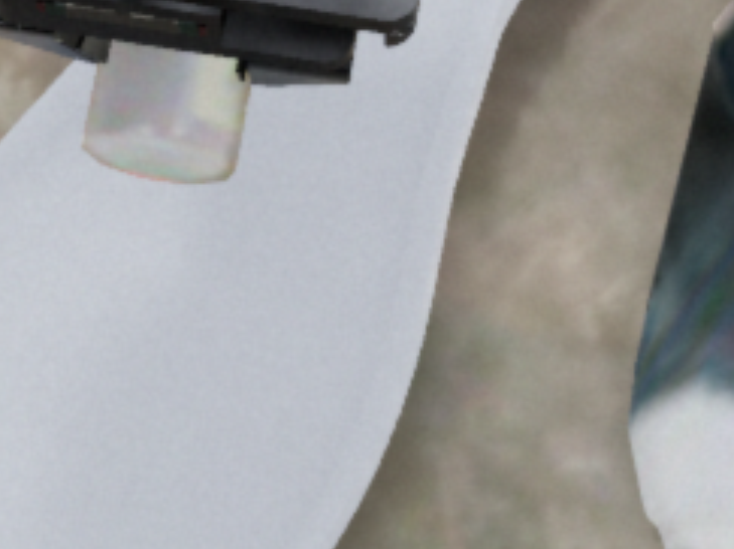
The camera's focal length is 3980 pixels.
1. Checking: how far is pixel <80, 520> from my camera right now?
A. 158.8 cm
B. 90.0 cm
B
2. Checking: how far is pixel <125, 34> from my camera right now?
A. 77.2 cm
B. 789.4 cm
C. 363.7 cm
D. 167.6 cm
A
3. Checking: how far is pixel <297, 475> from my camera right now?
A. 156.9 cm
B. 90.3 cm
B
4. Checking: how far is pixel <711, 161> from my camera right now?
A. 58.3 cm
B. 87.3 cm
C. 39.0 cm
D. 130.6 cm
B
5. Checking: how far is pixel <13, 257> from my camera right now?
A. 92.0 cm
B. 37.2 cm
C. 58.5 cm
A
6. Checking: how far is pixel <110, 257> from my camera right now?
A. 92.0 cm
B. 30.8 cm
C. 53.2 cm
A
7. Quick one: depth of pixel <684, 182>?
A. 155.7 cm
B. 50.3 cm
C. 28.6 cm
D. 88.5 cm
D
